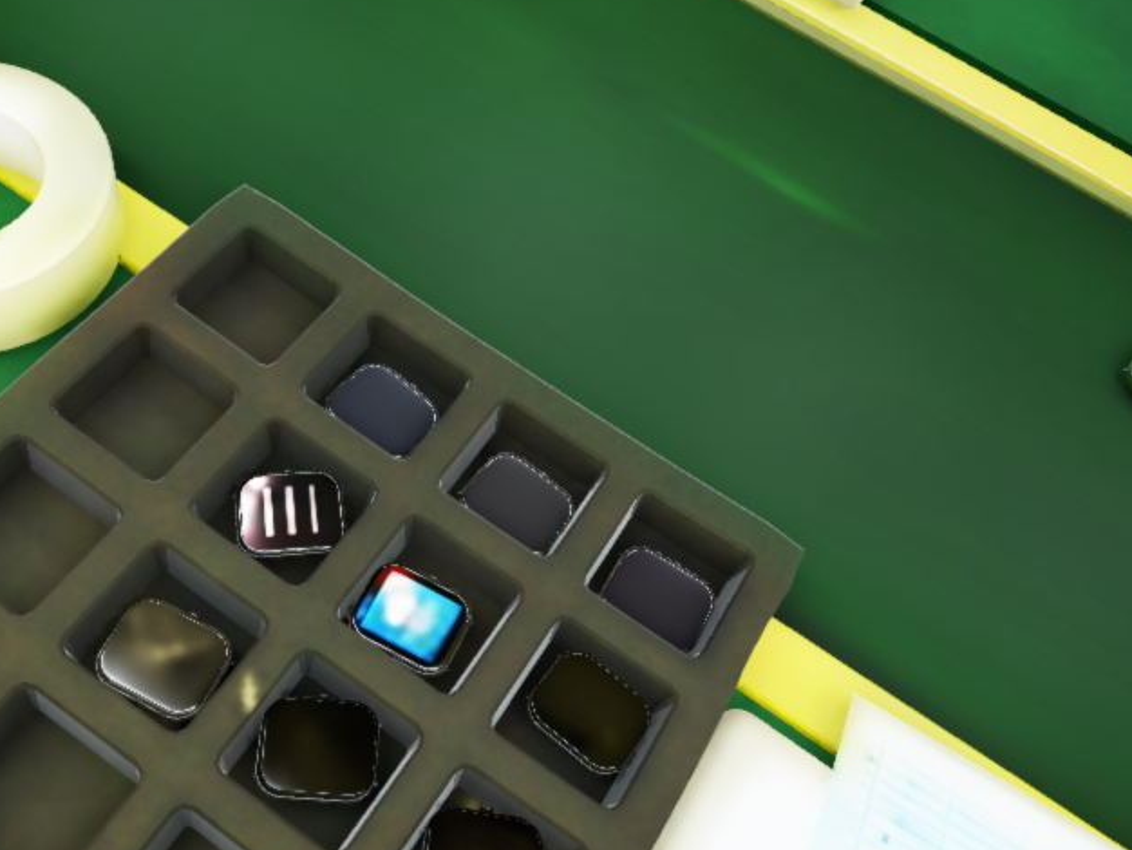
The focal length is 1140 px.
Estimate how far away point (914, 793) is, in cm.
49.2
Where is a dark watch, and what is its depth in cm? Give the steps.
Position in the image: (563, 713)
Edge pixels: (544, 678), (634, 747)
Apparent span = √((634 − 544)² + (747 − 678)²) = 113 px
True span ≈ 4.8 cm
Depth = focal length × true span ÷ apparent span = 1140 × 4.8 ÷ 113 = 48.4 cm
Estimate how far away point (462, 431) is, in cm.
53.4
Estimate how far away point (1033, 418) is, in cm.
64.1
